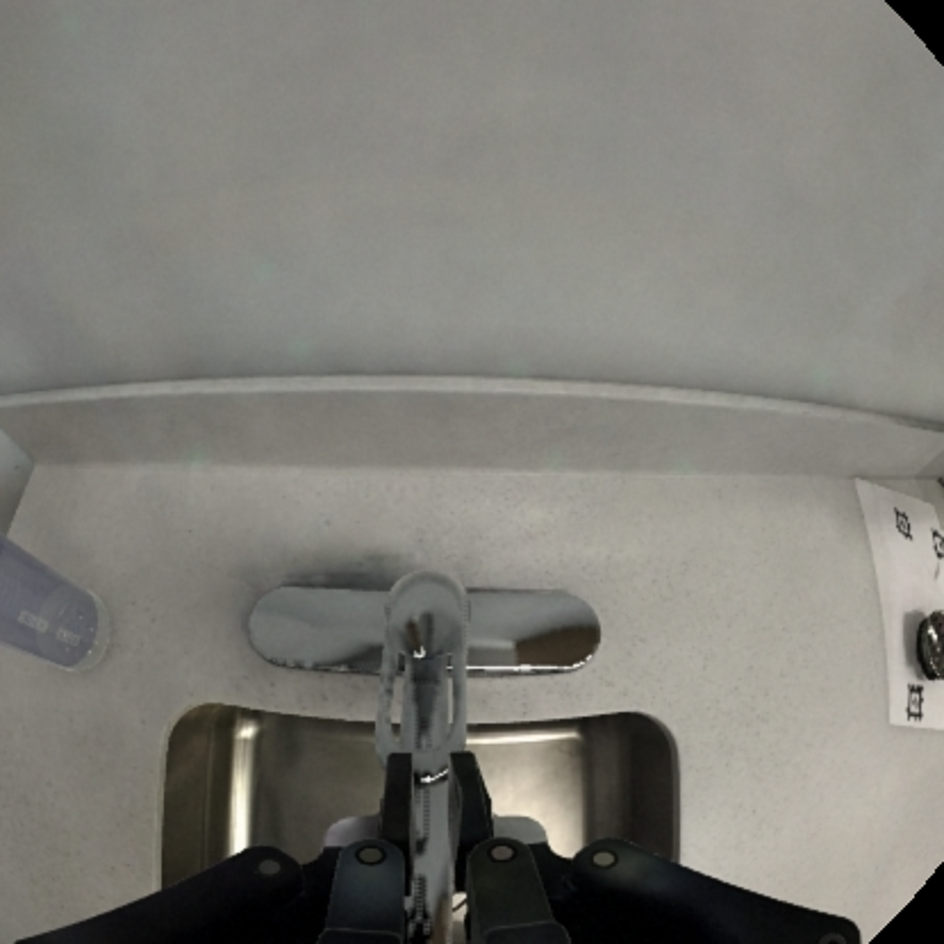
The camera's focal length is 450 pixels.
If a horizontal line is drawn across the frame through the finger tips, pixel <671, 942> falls below it.
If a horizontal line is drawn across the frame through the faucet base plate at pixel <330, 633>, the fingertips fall below it.
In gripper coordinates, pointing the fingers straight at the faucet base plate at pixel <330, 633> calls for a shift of 6 cm to the left and 2 cm down.
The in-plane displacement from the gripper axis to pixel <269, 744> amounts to 15 cm to the left and 18 cm down.
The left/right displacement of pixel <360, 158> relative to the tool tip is 3 cm to the left.
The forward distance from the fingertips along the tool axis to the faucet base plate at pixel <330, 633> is 19 cm.
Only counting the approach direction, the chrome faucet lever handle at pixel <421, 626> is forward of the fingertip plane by 10 cm.
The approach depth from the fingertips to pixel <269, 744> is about 28 cm.
